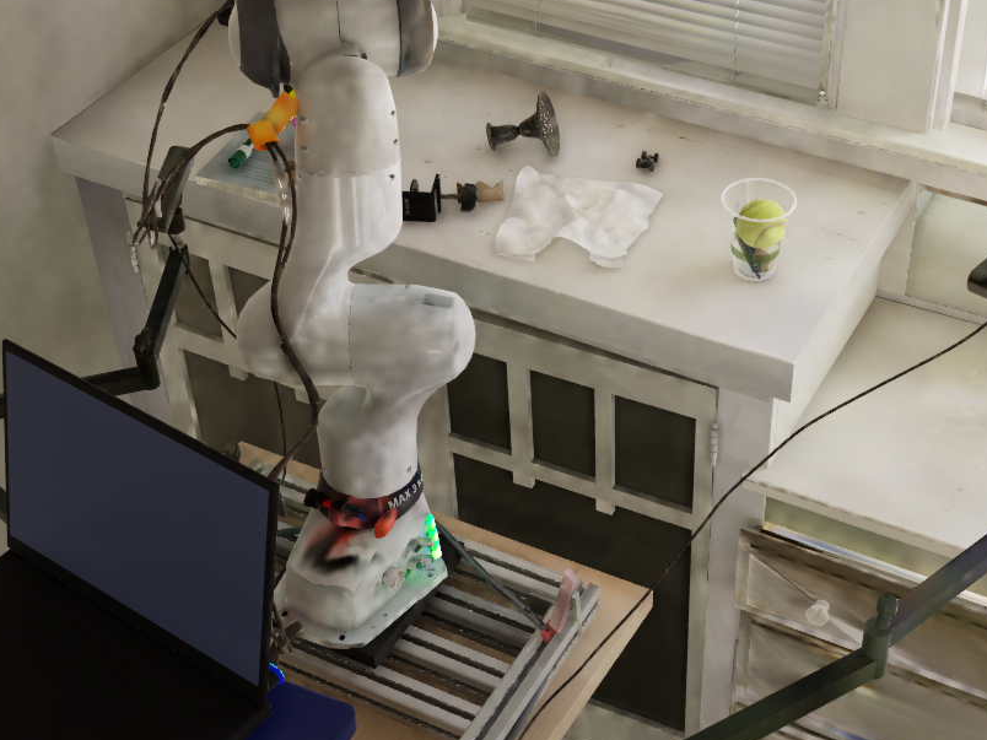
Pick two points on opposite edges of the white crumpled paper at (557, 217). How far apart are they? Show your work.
Actual span ≈ 18.2 cm
Endpoints: (509, 210), (641, 231)
Span in the image = √((641 − 509)² + (231 − 210)²) = 134 px
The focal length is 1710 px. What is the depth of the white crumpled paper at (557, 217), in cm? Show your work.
Distance = focal length × actual span / span in the image = 1710 × 18.2 / 134 = 232.3 cm
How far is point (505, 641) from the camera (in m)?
1.98
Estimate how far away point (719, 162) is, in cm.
241.1
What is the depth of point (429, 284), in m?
2.29
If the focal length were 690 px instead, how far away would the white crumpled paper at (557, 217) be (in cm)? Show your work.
Distance = focal length × actual span / span in the image = 690 × 18.2 / 134 = 93.7 cm
